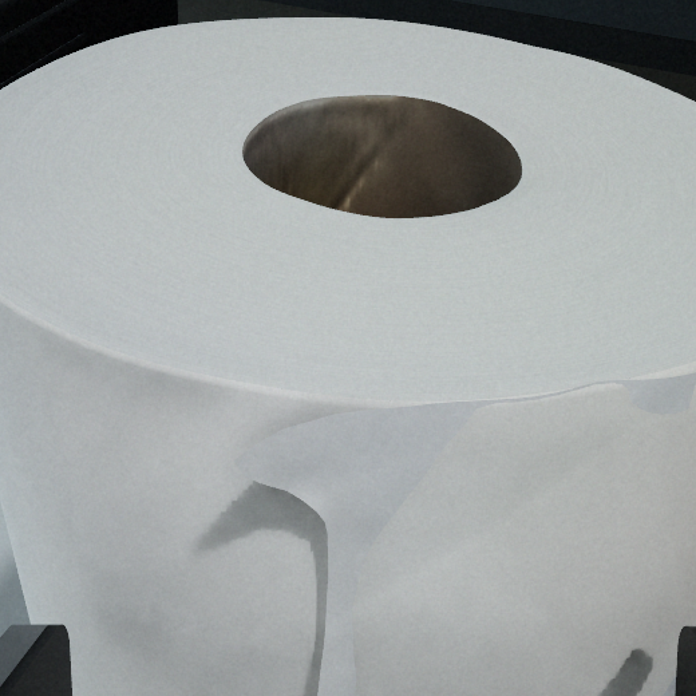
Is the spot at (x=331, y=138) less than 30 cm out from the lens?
yes
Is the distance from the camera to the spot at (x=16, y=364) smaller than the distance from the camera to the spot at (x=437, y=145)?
yes
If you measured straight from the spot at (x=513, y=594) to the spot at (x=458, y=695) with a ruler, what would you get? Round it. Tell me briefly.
roughly 2 cm
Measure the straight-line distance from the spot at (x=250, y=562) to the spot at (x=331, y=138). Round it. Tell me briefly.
About 9 cm.
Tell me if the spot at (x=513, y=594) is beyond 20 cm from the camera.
no
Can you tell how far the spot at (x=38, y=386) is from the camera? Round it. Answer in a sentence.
Its depth is about 13 cm.
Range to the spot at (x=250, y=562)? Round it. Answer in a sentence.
The spot at (x=250, y=562) sits about 13 cm away.
